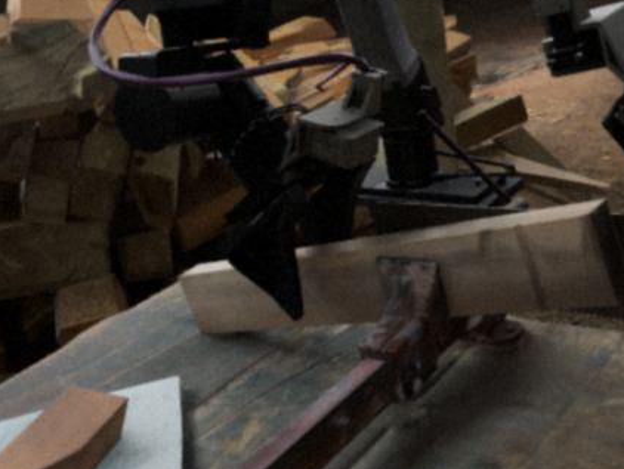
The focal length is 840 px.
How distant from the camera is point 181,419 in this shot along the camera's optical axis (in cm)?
65.7

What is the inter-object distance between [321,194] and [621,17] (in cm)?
28.8

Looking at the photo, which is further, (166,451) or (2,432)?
(2,432)

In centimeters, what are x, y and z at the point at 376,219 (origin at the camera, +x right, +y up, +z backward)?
(5.0, 1.2, -65.7)

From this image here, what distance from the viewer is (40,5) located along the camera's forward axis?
46.00 inches

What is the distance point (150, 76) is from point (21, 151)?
2.510ft

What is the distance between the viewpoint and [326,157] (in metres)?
0.590

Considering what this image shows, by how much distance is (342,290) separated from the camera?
67.1 centimetres

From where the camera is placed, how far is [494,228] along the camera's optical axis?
56.0 cm

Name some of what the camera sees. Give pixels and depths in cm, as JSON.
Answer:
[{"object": "long light brown wooden plank", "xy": [481, 268], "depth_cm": 57.8}, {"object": "white rectangular slab", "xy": [154, 454], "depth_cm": 62.0}, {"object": "tapered wooden offcut", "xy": [65, 449], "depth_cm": 60.5}]

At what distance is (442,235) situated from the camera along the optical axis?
1.935 ft

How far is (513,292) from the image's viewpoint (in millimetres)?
569

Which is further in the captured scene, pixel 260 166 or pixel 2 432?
pixel 2 432

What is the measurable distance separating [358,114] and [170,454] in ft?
0.929

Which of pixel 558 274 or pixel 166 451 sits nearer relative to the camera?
pixel 558 274

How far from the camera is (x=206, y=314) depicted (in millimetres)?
797

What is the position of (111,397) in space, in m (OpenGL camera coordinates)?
(-0.155, -0.125, -0.646)

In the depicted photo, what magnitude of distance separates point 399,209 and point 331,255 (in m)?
0.067
